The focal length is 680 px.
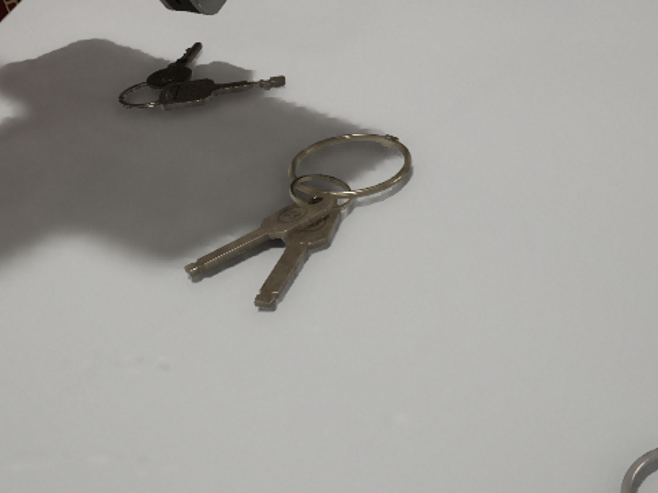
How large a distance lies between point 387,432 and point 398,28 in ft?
0.732

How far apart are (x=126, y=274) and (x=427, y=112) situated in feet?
0.393

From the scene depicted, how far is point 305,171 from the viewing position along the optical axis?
8.79 inches

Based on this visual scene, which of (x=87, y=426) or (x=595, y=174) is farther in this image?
(x=595, y=174)

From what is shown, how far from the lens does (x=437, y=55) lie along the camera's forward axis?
283 mm

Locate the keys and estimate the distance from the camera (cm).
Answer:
(318,226), 19.3 cm

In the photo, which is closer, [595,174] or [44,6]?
[595,174]

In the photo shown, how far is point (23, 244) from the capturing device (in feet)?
0.689

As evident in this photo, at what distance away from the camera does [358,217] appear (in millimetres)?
199

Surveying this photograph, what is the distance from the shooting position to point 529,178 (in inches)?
7.98

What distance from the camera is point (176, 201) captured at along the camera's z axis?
0.717 feet

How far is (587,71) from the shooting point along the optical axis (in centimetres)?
25.3

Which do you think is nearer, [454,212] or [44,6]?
[454,212]

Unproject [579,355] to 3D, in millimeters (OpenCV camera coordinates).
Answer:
(53, 23, 146)

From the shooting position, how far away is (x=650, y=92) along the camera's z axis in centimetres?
23.4

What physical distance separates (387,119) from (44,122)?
0.142 metres

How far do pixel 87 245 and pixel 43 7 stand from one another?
268 millimetres

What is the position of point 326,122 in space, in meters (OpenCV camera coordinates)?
(-0.001, -0.045, 0.249)
